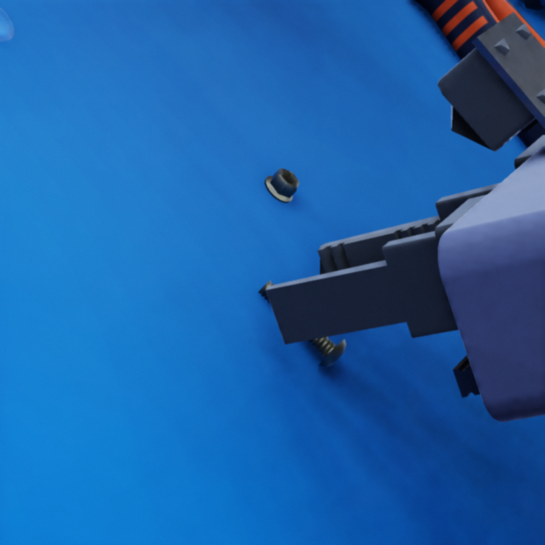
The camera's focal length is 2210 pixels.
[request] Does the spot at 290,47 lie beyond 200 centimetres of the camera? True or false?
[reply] false
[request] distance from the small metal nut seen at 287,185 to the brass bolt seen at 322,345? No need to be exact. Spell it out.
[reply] six centimetres
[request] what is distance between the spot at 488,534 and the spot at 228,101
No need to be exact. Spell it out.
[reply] fifteen centimetres
